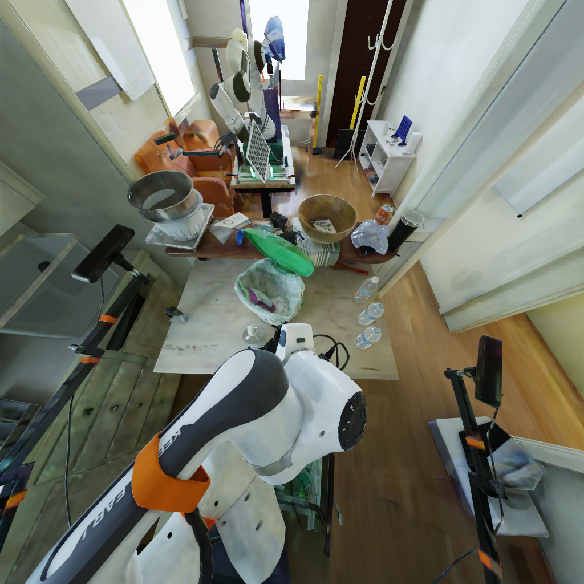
teleop here, will the large wooden bowl seen at <330, 224> fit between the pads at 26 in open? Write 1 for yes and 0 for no. Answer: 1
In the actual world, the black tumbler seen at <394, 244> is how far from the steel bowl seen at <181, 197>? Answer: 42.5 in
the steel bowl seen at <181, 197> or the kitchen drawer seen at <128, 428> nearer to camera Answer: the steel bowl
Q: distance between the large wooden bowl seen at <330, 224> and the kitchen drawer seen at <128, 428>? Answer: 64.6 in
